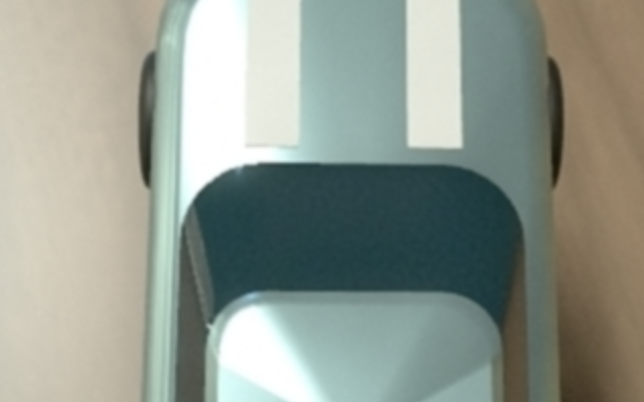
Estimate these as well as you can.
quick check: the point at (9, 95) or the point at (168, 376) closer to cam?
the point at (168, 376)

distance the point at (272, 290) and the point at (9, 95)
7.0 cm

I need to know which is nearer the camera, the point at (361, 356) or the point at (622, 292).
the point at (361, 356)

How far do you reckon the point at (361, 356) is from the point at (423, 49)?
2.7 cm

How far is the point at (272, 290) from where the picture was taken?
11.4 cm

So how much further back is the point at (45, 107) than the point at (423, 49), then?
4.9 cm

